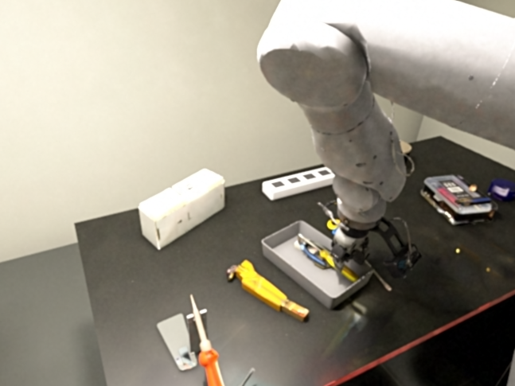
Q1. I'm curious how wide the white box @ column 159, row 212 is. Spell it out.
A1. One hundred ten millimetres.

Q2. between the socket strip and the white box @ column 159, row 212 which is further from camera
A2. The socket strip.

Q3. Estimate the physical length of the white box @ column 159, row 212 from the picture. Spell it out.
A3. Two hundred thirty-nine millimetres.

